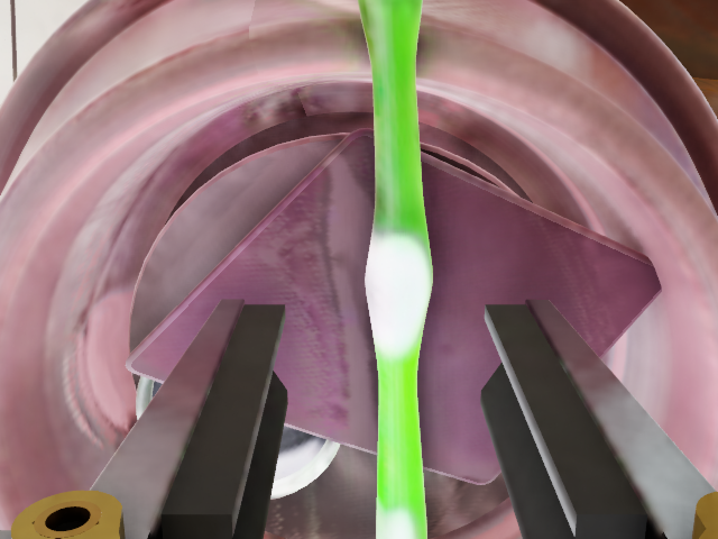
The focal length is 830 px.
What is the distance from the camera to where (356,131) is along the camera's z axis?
165 millimetres

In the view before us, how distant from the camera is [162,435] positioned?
103 mm

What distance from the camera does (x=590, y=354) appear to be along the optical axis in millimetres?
127

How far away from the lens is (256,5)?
6.12 inches

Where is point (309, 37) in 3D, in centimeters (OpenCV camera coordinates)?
(-0.9, -4.0, 14.2)

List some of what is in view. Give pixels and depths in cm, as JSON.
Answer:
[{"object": "green toothbrush", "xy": [397, 471], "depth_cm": 18.1}]

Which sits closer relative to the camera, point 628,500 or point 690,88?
point 628,500

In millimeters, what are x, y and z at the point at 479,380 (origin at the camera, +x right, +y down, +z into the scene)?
(26, 24, 182)

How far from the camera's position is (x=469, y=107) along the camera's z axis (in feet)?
0.61

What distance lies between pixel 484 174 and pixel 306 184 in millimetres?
43

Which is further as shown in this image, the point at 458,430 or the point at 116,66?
the point at 458,430

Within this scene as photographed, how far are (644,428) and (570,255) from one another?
0.236 ft

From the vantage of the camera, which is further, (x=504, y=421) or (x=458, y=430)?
(x=458, y=430)

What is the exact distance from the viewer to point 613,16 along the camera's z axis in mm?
184

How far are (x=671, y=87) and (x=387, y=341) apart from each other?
0.292 feet

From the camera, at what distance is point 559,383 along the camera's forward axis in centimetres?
11.9

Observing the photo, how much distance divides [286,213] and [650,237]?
7.3cm

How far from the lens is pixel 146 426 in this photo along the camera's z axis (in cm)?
10.5
